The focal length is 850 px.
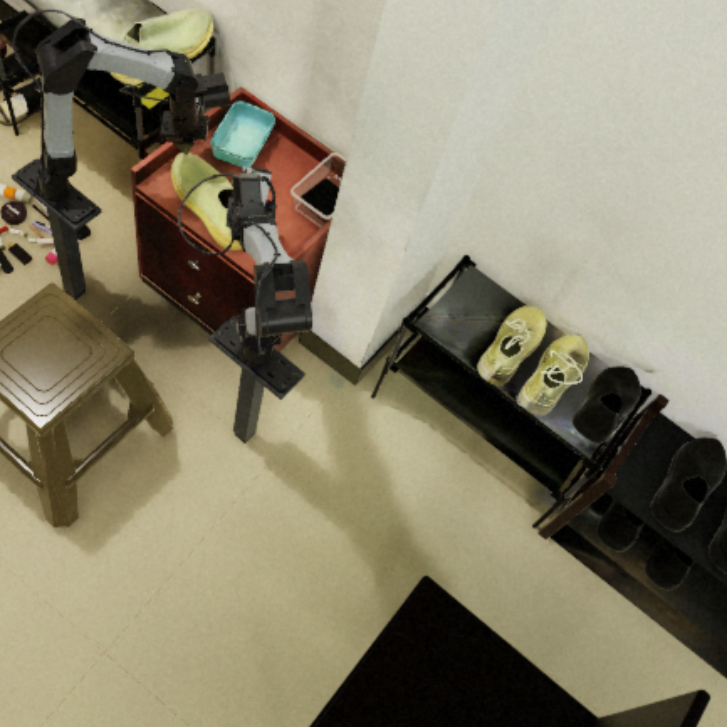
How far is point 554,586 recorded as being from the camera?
7.158ft

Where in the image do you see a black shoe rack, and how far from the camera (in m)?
(430, 360), 2.214 m

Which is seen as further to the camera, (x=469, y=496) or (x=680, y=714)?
(x=469, y=496)

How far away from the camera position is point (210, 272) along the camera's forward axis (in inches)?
81.65

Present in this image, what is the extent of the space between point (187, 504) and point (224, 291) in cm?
53.1

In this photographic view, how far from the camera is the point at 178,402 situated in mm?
2227

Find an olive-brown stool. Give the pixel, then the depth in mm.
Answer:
(59, 353), 1809 mm

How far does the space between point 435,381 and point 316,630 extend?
66.7 centimetres

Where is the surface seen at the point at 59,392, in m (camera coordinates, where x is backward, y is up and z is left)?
(-1.767, -0.059, 0.631)

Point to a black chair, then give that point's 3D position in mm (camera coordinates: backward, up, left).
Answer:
(449, 704), at (-1562, -611, -153)

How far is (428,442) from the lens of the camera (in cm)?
230.6

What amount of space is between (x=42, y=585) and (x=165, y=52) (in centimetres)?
121.0

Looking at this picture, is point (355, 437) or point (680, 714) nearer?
point (680, 714)

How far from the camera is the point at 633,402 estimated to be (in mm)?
1949

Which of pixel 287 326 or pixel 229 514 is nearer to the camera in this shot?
pixel 287 326

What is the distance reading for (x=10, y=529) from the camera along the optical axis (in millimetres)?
2001

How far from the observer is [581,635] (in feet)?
7.008

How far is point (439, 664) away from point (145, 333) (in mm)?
1199

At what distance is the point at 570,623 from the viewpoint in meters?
2.145

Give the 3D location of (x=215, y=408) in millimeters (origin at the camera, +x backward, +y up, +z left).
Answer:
(-2238, -118, 388)
